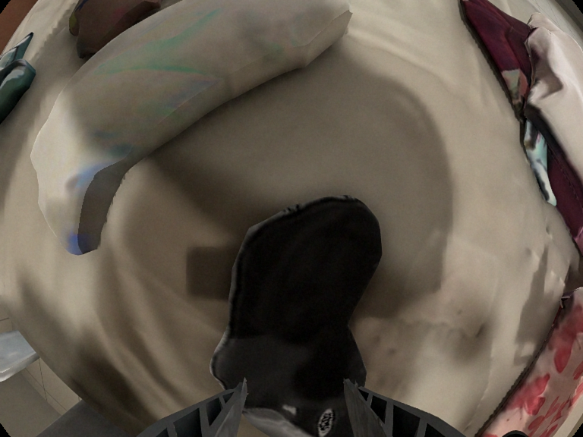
Would you need to slide right to line up with the white rolled garment at (169,70)? True or false? -> False.
My fingers vs point (31,240): how far apart, left to right? -> Left by 245 mm.
so is point (414,150) left of the tool tip or what
True or false? -> False.
How far to the left or right of where the gripper is pointing is point (344,248)? -> Right by 25 mm.
